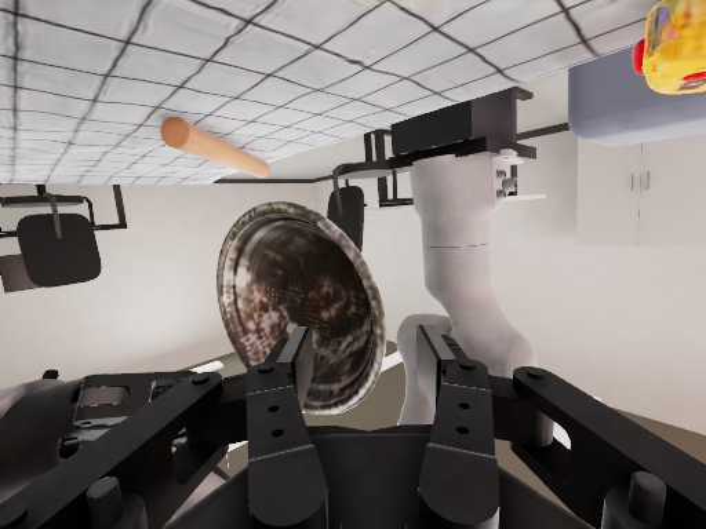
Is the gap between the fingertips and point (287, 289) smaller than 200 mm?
Yes
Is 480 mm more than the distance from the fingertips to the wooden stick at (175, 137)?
Yes
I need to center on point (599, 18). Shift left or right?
Pretty sure it's right.
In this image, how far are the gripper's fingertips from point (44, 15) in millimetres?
Around 188 mm to point (44, 15).
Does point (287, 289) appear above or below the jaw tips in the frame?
Point (287, 289) appears above the jaw tips in the frame.
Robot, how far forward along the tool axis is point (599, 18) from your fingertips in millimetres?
53 mm more.
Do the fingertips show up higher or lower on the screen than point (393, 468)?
The fingertips are higher in the photo.
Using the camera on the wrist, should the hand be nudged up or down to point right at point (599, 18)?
That's a move up.
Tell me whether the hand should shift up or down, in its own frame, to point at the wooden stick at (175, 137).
You'd move up.
